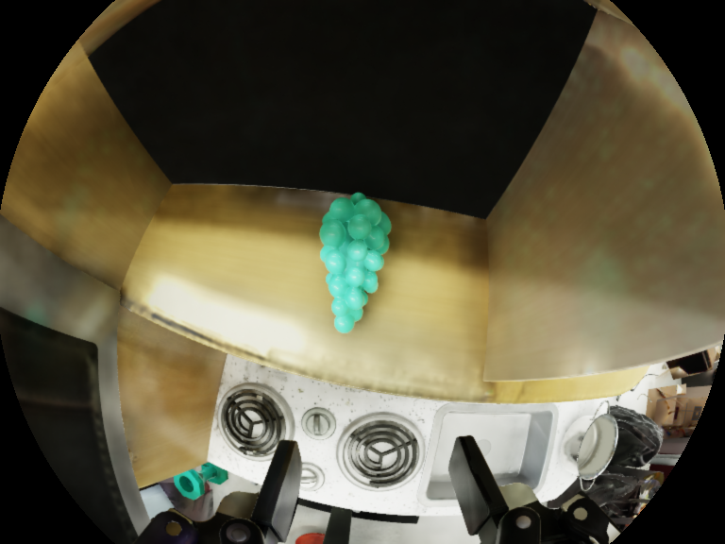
How far off is the green grape toy at pixel <355, 232> from the spot at <247, 332> in cm? Return JSON.

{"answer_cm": 9.3}

Estimate how far from the lens the green grape toy at pixel <355, 232> is. (Unit: cm) Return JSON.

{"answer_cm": 12.9}

What's the camera depth reading for the spot at <153, 405> in cm? Return JSON.

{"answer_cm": 19.7}

